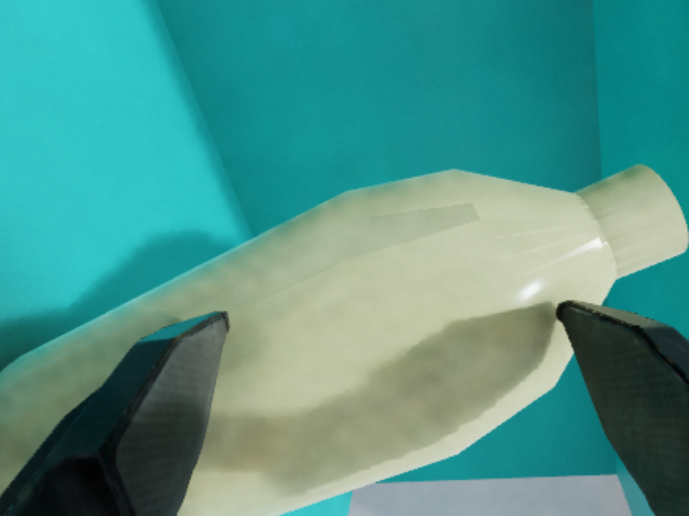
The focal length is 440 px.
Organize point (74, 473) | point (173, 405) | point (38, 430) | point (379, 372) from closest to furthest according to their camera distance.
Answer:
1. point (74, 473)
2. point (173, 405)
3. point (379, 372)
4. point (38, 430)

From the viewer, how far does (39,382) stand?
0.490 ft

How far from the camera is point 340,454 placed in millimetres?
118

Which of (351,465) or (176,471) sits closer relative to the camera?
(176,471)

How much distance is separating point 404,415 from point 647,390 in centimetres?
5.5

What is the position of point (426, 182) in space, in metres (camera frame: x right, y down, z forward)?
(0.025, -0.022, 0.130)

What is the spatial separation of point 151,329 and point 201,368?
5.2 centimetres

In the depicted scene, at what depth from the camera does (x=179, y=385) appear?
82mm

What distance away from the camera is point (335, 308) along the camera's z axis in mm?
112

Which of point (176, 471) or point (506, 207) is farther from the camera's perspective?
point (506, 207)

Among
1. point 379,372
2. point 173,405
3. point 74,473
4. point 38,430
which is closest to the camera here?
point 74,473

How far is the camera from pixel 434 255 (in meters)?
0.111

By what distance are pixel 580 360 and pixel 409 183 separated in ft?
0.219

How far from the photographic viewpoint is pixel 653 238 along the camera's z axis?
0.118 meters

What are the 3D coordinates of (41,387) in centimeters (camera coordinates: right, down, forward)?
(-9.6, 4.1, 14.7)

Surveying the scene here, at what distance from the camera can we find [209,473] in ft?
0.407

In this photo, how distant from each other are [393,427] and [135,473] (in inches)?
2.55

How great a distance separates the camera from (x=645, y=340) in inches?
2.94

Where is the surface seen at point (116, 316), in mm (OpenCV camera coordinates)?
(-76, 20, 155)

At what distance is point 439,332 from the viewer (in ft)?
0.351

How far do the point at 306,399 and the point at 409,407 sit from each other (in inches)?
1.03

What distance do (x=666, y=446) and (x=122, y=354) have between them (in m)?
0.137

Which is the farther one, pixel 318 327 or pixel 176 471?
pixel 318 327
